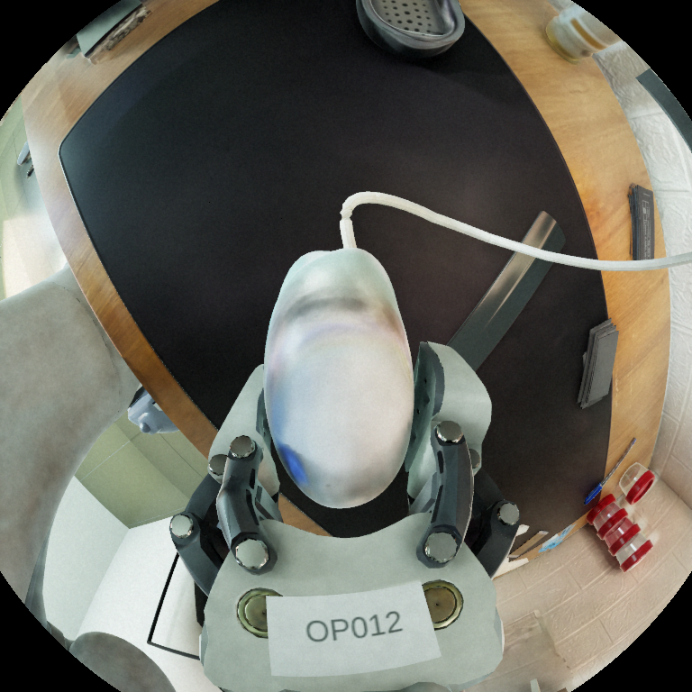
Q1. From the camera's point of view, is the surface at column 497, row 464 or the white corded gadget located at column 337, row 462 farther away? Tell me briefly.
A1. The surface at column 497, row 464 sits farther back.

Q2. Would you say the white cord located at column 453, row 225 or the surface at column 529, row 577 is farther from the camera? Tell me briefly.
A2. The surface at column 529, row 577 is further away.

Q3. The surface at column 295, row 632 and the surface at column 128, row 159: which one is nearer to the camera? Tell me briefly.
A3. The surface at column 295, row 632.

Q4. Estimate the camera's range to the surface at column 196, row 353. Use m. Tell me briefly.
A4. Somewhere near 0.212 meters.

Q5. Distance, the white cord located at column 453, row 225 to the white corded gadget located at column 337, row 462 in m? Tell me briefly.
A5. About 0.131 meters.

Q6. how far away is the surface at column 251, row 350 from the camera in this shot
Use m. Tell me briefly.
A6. It's about 0.212 meters away.

